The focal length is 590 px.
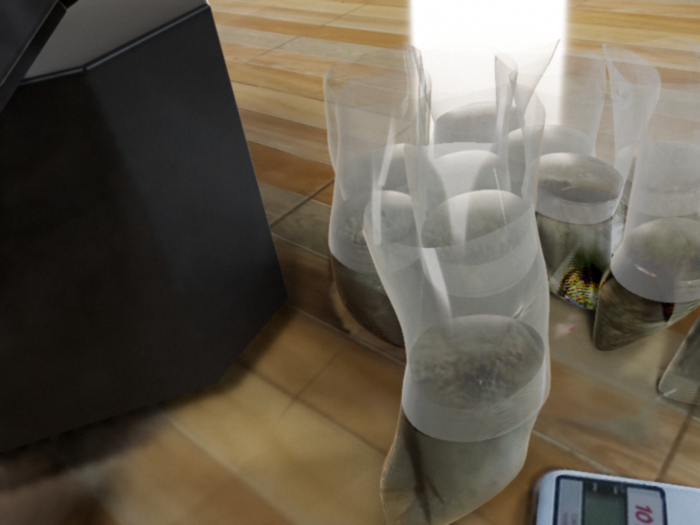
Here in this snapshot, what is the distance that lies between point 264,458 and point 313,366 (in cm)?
8.0

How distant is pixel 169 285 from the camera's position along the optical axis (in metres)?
0.330

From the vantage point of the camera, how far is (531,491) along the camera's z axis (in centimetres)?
34.3

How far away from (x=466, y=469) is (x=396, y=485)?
0.124 feet

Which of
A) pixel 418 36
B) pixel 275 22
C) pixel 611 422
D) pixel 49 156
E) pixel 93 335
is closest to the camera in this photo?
pixel 49 156

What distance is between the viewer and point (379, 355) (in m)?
0.441

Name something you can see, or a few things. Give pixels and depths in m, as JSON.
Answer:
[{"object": "filled translucent bag", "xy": [455, 336], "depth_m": 0.279}]

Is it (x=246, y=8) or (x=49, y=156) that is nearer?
(x=49, y=156)

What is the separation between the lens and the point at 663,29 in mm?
856

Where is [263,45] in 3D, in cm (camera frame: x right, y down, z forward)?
(-15.2, -38.4, 105.0)

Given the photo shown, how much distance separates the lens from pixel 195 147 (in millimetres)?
324

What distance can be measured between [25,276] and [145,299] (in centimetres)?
6.0

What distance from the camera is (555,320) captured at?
0.444 meters

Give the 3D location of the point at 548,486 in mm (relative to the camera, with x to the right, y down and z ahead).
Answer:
(109, 123, 327)

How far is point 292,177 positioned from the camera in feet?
2.190

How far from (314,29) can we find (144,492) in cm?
90.7

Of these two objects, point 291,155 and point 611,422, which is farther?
point 291,155

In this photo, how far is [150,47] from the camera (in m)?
0.284
